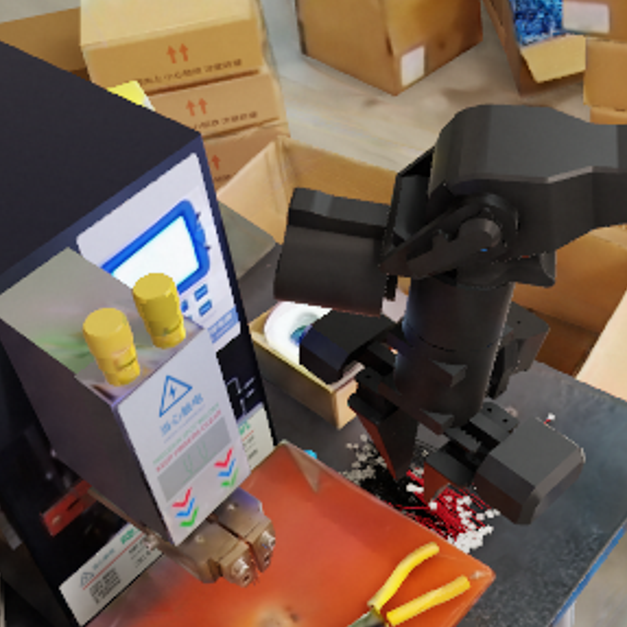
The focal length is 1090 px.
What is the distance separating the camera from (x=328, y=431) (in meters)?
1.00

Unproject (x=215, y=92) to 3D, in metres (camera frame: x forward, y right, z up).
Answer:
(2.103, -0.188, 0.421)

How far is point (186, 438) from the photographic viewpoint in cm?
61.2

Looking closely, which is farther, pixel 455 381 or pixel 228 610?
pixel 228 610

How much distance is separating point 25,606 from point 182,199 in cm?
40.3

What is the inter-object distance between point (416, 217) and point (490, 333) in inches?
3.19

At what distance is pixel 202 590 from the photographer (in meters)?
0.76

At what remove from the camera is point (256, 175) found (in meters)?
1.83

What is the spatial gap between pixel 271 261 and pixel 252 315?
84 millimetres

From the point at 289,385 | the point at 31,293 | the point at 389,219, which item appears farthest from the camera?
the point at 289,385

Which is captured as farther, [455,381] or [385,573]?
[385,573]

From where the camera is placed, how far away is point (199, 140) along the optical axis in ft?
2.32

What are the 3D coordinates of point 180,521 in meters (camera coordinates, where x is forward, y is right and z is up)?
(0.636, -0.078, -0.122)

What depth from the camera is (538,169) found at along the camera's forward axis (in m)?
0.52

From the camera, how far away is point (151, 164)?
27.14 inches

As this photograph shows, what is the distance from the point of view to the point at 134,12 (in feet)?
6.69

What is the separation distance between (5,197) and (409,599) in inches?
14.73
